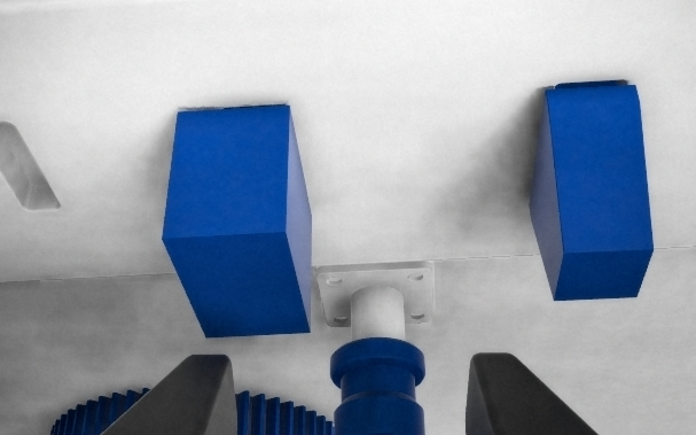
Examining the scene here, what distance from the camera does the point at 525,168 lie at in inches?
4.28

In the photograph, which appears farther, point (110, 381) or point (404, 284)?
point (110, 381)

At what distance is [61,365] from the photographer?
6.67 inches

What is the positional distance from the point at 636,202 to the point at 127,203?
0.06 metres

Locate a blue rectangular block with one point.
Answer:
[581, 161]

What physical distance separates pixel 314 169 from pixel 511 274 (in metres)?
0.05

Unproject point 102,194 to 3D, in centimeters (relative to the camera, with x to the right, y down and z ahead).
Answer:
(-2.9, -0.3, 11.2)

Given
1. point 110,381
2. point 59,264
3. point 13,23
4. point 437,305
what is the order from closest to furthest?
point 13,23 < point 59,264 < point 437,305 < point 110,381

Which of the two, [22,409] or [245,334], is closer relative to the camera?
[245,334]

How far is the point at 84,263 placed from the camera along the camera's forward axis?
0.411 feet

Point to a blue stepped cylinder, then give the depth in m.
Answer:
[391, 425], 0.129 m

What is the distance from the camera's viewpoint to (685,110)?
10.1 centimetres

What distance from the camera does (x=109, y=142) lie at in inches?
4.10

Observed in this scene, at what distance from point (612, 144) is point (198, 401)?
0.157 feet

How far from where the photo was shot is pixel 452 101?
0.10 meters

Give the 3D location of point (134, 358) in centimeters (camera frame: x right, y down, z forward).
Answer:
(-3.8, 2.5, 16.7)

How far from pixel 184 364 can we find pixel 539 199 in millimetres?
44

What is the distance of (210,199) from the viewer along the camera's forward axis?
9.2 centimetres

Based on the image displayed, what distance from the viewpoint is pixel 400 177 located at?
11.0 cm
